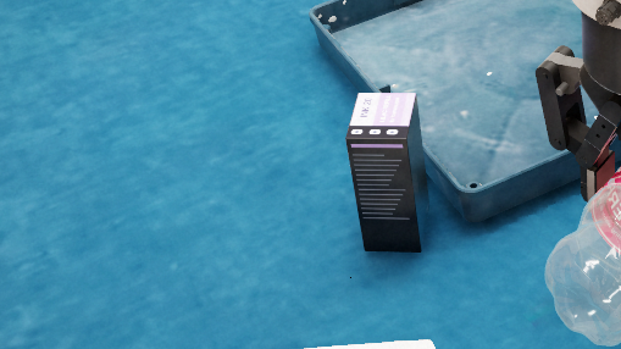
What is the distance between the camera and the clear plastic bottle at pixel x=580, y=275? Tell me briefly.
I'd estimate 25.6 inches.

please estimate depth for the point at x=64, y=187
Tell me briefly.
The camera is 36.3 inches from the point at x=64, y=187.

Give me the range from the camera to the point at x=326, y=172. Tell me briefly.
The depth is 35.0 inches.

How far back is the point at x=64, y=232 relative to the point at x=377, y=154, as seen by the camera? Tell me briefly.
It's 4.8 inches farther away.

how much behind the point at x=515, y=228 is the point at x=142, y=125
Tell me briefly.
6.1 inches.

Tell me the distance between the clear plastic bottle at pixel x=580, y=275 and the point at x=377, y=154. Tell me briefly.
I get 6.5 inches.

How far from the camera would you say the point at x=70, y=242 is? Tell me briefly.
Its depth is about 34.4 inches.

